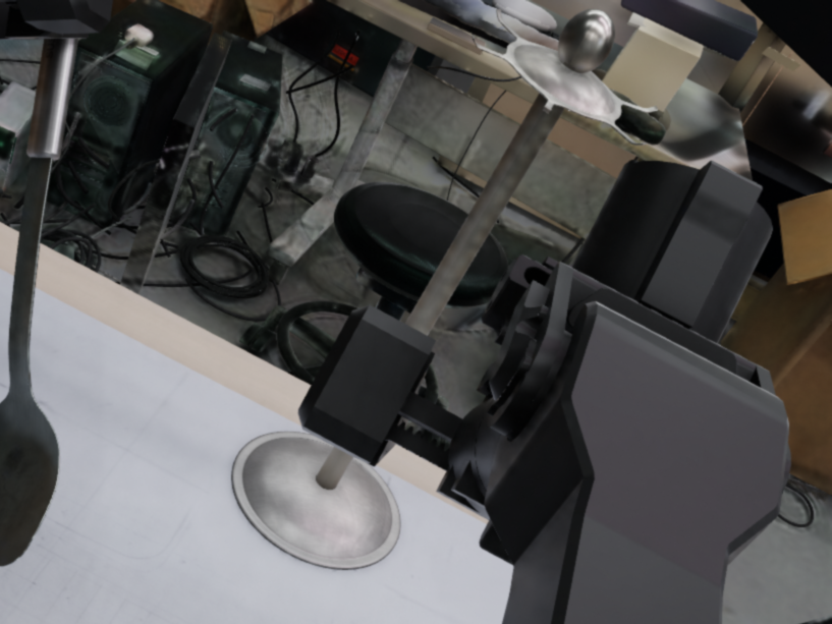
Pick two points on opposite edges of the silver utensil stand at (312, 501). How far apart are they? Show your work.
Actual size ~ 15.0 cm
Opposite edges: (234, 460), (395, 544)
Size in pixels = sqrt((395 - 234)**2 + (544 - 460)**2) = 182 px
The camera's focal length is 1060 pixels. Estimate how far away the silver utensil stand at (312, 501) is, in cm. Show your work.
Depth = focal length * actual size / size in pixels = 1060 * 15.0 / 182 = 87.4 cm
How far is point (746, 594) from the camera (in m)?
2.12
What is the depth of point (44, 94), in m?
0.62
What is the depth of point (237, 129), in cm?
219.7
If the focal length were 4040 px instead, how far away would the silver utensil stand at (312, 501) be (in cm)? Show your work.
Depth = focal length * actual size / size in pixels = 4040 * 15.0 / 182 = 333.0 cm
